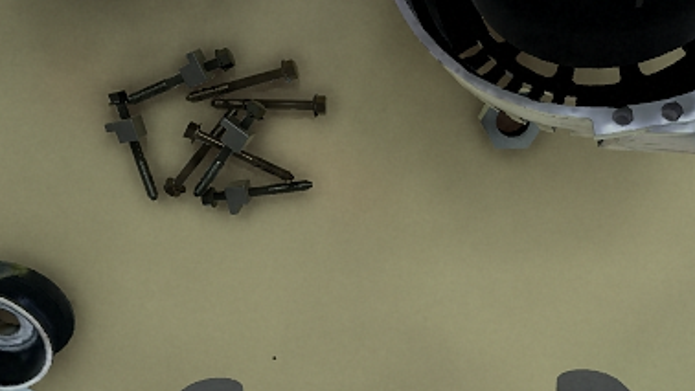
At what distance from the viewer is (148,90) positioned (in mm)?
265

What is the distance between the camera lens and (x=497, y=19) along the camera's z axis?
0.182 m

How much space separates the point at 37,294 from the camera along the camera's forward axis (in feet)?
0.969

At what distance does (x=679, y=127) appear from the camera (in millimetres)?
156

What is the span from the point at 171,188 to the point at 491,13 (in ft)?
0.534

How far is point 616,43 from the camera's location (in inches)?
6.46

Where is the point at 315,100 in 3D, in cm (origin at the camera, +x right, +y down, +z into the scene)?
(-1.3, -4.0, 26.0)

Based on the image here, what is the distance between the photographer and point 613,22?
0.156 m

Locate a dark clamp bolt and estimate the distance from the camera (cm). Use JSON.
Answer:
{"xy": [239, 136], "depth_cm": 26.0}

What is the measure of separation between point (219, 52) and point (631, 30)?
16.3cm

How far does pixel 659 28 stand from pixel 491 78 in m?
0.068

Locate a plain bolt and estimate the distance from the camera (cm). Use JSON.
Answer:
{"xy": [317, 103], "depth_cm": 26.0}

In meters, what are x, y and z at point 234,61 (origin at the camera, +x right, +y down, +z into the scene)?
(-0.047, -0.056, 0.261)

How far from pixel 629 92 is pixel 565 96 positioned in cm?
2.1

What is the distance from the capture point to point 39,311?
0.957 feet

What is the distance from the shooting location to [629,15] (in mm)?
154
